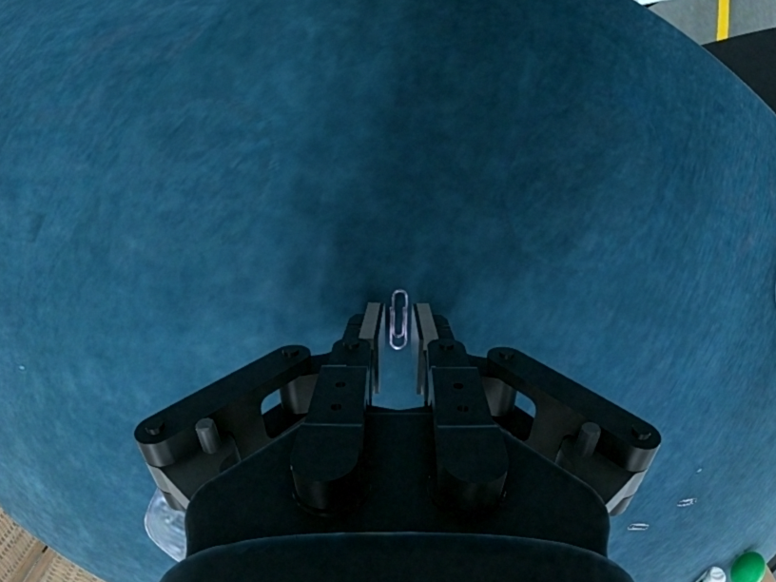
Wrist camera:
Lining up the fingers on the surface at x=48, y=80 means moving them 19.7 centimeters to the left and 14.3 centimeters up.
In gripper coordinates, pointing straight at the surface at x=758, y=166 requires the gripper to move up.
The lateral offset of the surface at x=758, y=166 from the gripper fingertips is 20.8 centimeters to the right.
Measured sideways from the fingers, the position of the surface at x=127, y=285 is 14.2 centimeters to the left.
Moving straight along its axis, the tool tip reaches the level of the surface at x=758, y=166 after 1.4 centimeters.
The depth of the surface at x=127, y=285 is 16.6 centimeters.
